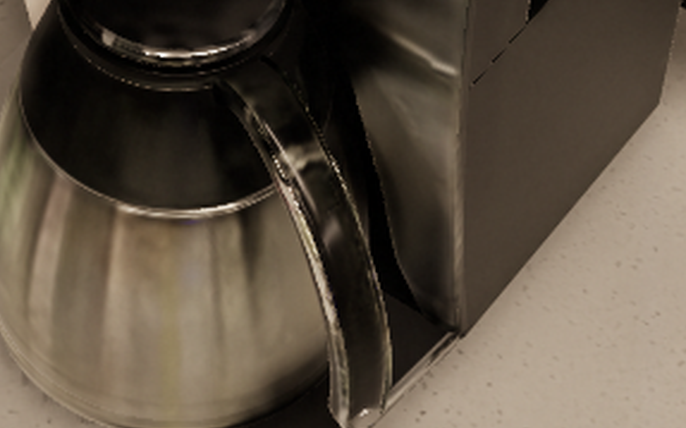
ok so the steel coffee carafe located at (x=180, y=264) and point (x=3, y=25), which one is further away from the camera in this shot
=> point (x=3, y=25)
Which would the camera see as farther away: point (x=586, y=144) or point (x=147, y=53)?
=> point (x=586, y=144)
Quick sanity check: point (x=261, y=374) more than 170 cm out from the camera? Reply YES or NO.
=> NO
I need the actual distance from the steel coffee carafe located at (x=180, y=264) to point (x=147, y=53), not the on-screen one. No need to be exact.
=> 9 cm
How far does the camera sit from point (x=187, y=378)? No need to be exact.
=> 107 cm
For the log: distance between point (x=3, y=25) and point (x=261, y=374)? No need to be exact.
=> 25 cm
Estimate the real-world distance between point (x=187, y=378) and point (x=677, y=393). No need to be exact.
=> 21 cm
How far off is point (x=677, y=393) from whoever took this picture? No need to be exact.
=> 114 cm
